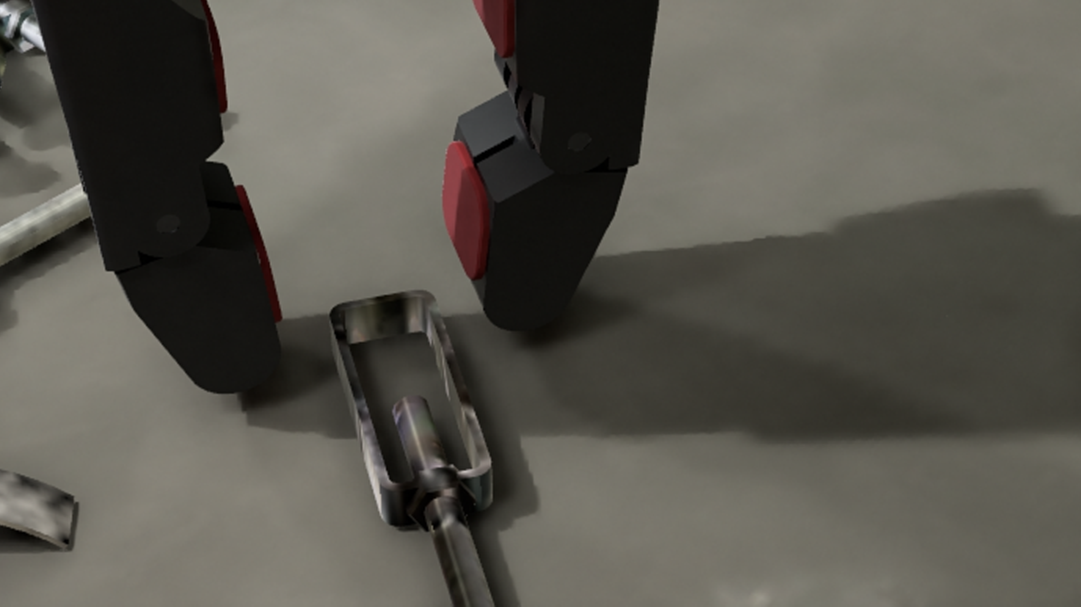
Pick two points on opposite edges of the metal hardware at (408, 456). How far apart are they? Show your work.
Actual size ≈ 3.1 cm
Endpoints: (367, 469), (483, 435)
Size in pixels = √((483 - 367)² + (469 - 435)²) = 121 px
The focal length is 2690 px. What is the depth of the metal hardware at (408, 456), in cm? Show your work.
Depth = focal length · actual size / size in pixels = 2690 · 3.1 / 121 = 68.9 cm
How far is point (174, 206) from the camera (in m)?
0.664
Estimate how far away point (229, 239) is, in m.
0.684
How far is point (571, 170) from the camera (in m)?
0.694
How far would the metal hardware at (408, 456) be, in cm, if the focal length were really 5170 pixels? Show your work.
Depth = focal length · actual size / size in pixels = 5170 · 3.1 / 121 = 132.5 cm
